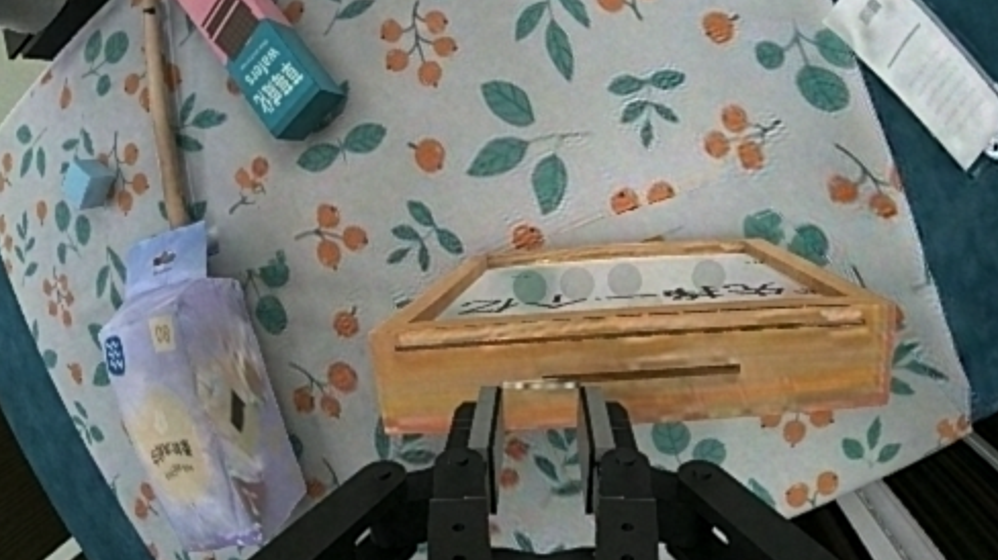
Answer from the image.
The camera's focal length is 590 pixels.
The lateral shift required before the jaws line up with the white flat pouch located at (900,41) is 28.0 centimetres right.
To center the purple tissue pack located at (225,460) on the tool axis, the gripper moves 24.5 centimetres left and 15.4 centimetres down.
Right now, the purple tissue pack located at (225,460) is 34.4 centimetres from the gripper tips.
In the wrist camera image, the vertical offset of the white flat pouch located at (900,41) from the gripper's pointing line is 16.7 centimetres up.
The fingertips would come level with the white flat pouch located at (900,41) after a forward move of 26.6 centimetres.
